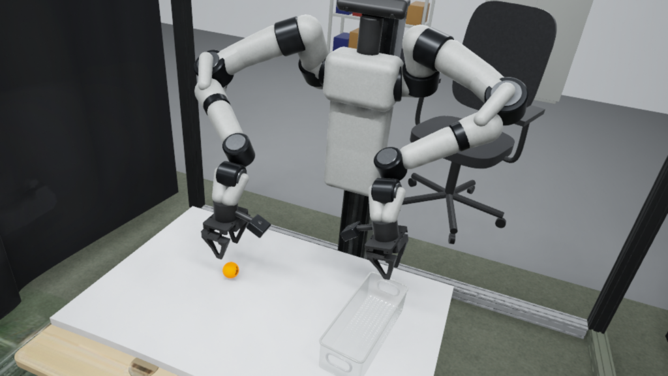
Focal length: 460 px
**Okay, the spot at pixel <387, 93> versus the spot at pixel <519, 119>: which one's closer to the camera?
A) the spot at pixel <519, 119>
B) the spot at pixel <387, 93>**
A)

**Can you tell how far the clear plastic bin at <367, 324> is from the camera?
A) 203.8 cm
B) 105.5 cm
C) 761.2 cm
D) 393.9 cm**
B)

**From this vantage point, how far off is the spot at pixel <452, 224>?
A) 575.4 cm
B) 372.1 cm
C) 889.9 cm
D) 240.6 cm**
D)

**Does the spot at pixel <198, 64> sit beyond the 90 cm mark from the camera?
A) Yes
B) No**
A)

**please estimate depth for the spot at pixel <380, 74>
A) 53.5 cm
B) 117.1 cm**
B)

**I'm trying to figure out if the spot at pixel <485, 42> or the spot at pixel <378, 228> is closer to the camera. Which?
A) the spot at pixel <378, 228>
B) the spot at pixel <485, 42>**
A)

